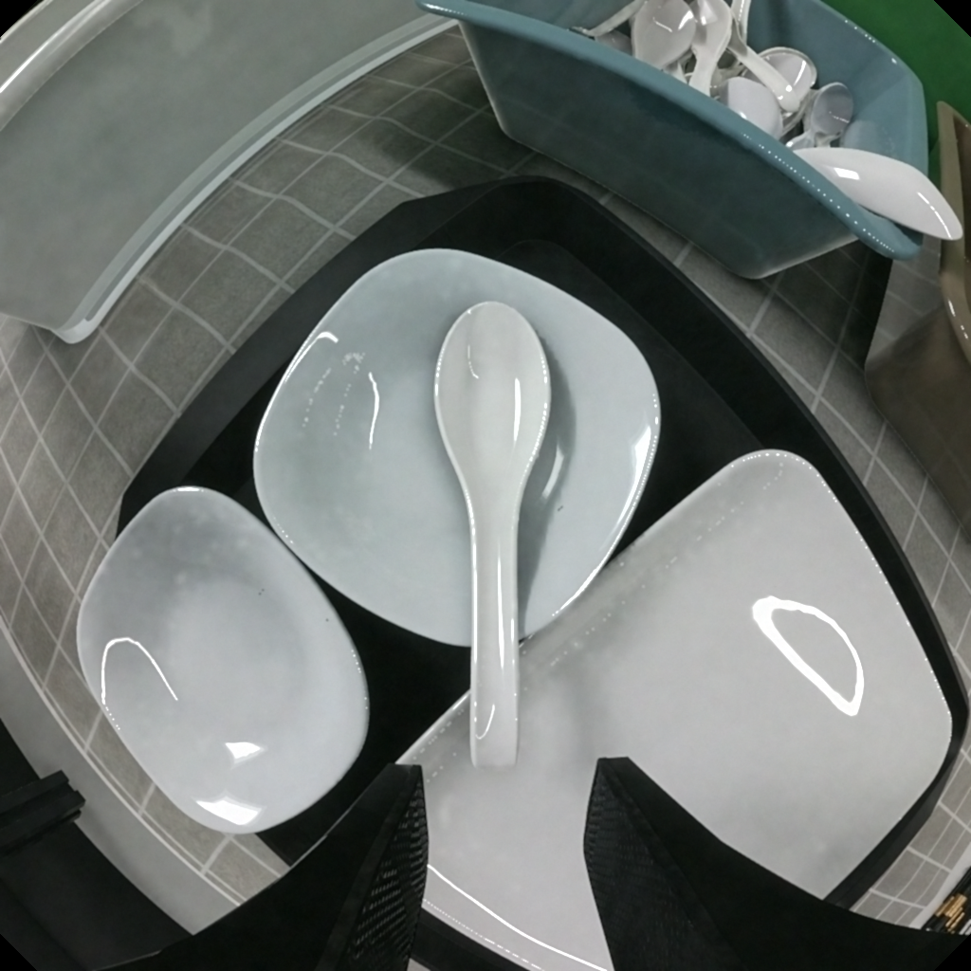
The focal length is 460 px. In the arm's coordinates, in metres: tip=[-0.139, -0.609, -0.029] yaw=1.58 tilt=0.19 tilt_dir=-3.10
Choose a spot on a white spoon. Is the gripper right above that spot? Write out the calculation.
White spoon: pixel (490, 385)
Spot straight below the gripper: (500, 701)
Gap right in the image ~ -0.003 m
Gap up in the image ~ 0.104 m
Image right, in the arm's axes = (cos(yaw), sin(yaw)) = (cos(1.58), sin(1.58)) = (-0.009, 1.000)
Image up, in the arm's axes = (-sin(yaw), cos(yaw)) = (-1.000, -0.009)
Move = gap right * image right + gap up * image up = -0.003 * (-0.009, 1.000) + 0.104 * (-1.000, -0.009) = (-0.104, -0.004) m
Target = tip + move = (-0.139, -0.609) + (-0.104, -0.004) = (-0.243, -0.613) m
Distance to move = sqrt((-0.104)**2 + (-0.004)**2) = 0.104 m
Lined up (within 0.02 m)? 0.104 >= 0.02, so no
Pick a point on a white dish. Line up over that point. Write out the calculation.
White dish: pixel (217, 688)
Spot straight below the gripper: (500, 701)
Gap right in the image ~ -0.117 m
Gap up in the image ~ -0.020 m (measured parallel to the ground, though from here the point appears above the landing spot)
Image right, in the arm's axes = (cos(yaw), sin(yaw)) = (cos(1.58), sin(1.58)) = (-0.009, 1.000)
Image up, in the arm's axes = (-sin(yaw), cos(yaw)) = (-1.000, -0.009)
Move = gap right * image right + gap up * image up = -0.117 * (-0.009, 1.000) + (-0.020) * (-1.000, -0.009) = (0.021, -0.117) m
Target = tip + move = (-0.139, -0.609) + (0.021, -0.117) = (-0.118, -0.726) m
Distance to move = sqrt(0.021**2 + (-0.117)**2) = 0.119 m
Lined up before moving (within 0.02 m)? 0.119 >= 0.02, so no
